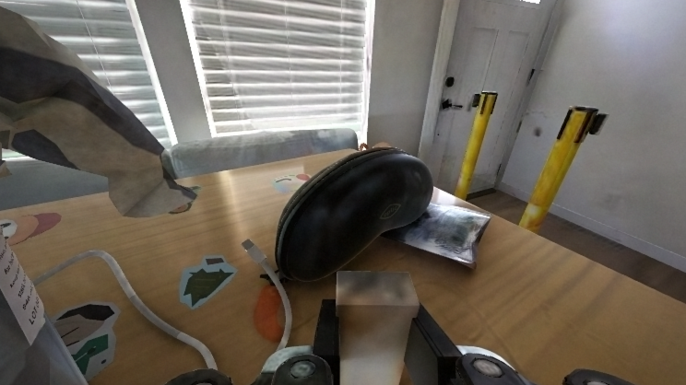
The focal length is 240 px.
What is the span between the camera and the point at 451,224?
0.216m

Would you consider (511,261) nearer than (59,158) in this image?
No

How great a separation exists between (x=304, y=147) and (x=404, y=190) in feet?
3.333

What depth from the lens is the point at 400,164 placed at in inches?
7.48

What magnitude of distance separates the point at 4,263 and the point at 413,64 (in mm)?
1714

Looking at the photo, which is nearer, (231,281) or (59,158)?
(59,158)

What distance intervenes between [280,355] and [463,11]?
1.949m

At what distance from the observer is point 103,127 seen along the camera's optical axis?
92 millimetres

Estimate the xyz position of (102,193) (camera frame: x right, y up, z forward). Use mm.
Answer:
(-294, -2, 298)

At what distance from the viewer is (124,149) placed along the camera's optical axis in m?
0.100

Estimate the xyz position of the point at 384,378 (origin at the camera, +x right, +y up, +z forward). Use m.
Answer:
(0.016, -0.073, 0.095)

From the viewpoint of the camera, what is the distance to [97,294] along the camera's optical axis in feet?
0.554

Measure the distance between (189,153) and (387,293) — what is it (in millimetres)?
1133

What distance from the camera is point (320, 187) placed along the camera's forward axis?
0.561ft

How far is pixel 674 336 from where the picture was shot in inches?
5.88

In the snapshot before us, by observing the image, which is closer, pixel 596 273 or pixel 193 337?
pixel 193 337

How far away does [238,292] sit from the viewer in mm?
172

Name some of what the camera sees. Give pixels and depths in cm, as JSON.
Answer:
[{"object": "barrier post", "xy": [573, 130], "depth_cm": 75.6}, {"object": "black case", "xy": [313, 240], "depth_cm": 15.5}, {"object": "white cable", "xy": [74, 260], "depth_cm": 15.6}]
